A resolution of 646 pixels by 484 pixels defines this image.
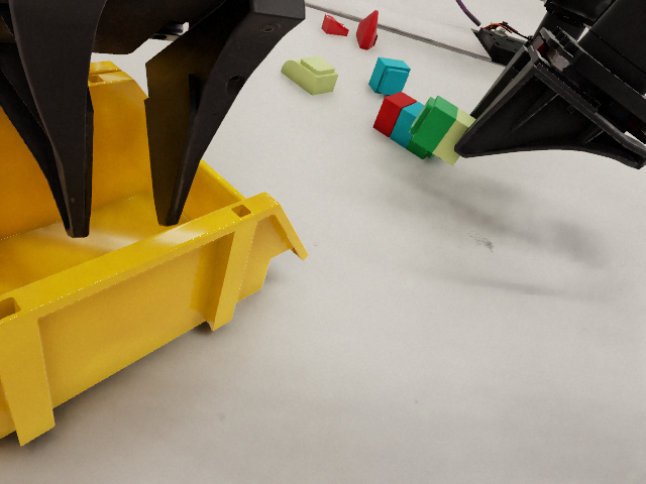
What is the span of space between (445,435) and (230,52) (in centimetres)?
20.0

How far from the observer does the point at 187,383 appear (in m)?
0.222

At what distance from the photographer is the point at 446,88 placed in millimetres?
594

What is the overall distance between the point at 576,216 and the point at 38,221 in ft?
1.411

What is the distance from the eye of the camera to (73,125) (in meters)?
0.167

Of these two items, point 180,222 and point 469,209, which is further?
point 469,209

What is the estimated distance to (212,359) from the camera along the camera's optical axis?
235mm

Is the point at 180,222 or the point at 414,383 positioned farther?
the point at 180,222

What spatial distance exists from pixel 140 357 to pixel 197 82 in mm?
125

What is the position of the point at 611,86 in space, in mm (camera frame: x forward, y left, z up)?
(304, -181, 98)

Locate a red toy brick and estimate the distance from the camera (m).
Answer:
[364, 41], 0.603 m

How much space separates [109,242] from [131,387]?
8.9cm

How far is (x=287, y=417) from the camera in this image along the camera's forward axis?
22.4 cm

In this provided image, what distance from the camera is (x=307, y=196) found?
35.2cm

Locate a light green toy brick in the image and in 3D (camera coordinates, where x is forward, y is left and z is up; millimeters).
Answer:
[321,79], at (468, 1, 158)

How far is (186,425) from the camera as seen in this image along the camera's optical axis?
0.683 feet

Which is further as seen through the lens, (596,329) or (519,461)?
(596,329)

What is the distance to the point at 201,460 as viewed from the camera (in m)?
0.200

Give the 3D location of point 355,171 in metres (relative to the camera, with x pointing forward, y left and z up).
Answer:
(0.395, -0.027, 0.057)
